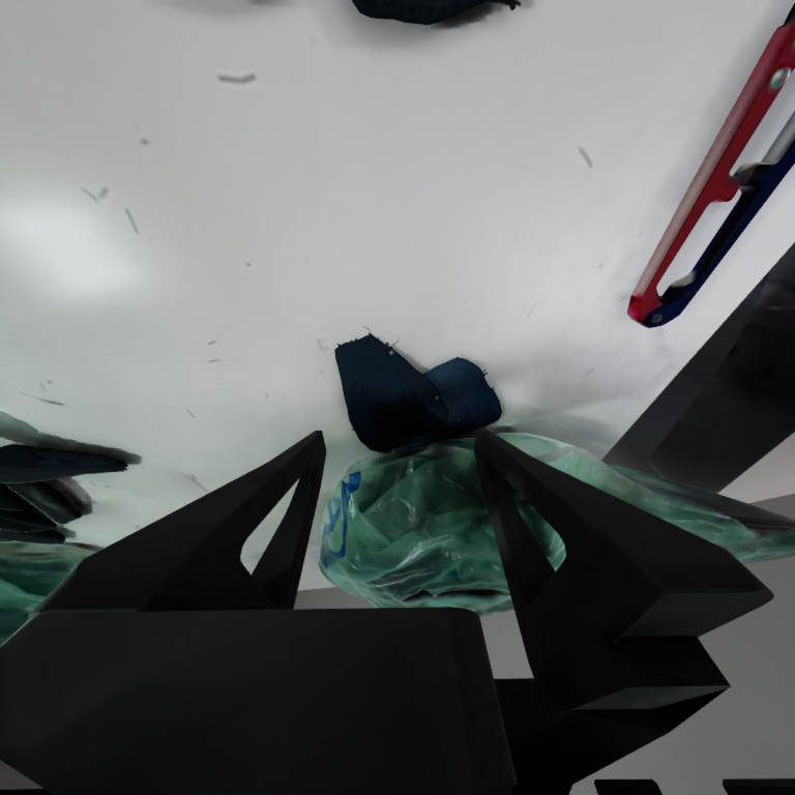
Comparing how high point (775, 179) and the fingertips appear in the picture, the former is higher.
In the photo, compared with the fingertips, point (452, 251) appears higher.
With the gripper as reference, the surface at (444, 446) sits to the right.
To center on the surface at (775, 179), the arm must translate right.
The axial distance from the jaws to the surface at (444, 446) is 0.016m.
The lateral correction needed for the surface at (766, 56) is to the right.
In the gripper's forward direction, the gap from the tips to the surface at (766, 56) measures 0.016m.
